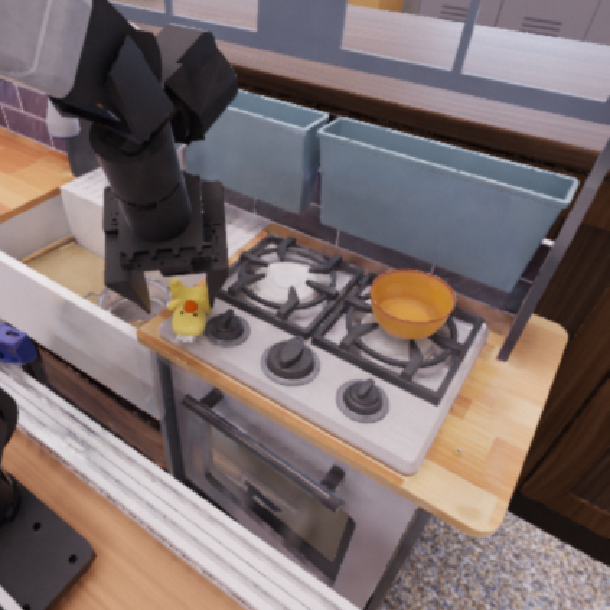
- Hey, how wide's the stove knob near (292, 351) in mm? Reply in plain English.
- Just about 47 mm.
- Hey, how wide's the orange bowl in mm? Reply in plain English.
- Just about 83 mm.
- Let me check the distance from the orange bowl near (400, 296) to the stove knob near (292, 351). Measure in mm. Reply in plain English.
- It comes to 146 mm.
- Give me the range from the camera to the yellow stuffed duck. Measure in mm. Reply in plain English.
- Somewhere near 531 mm.
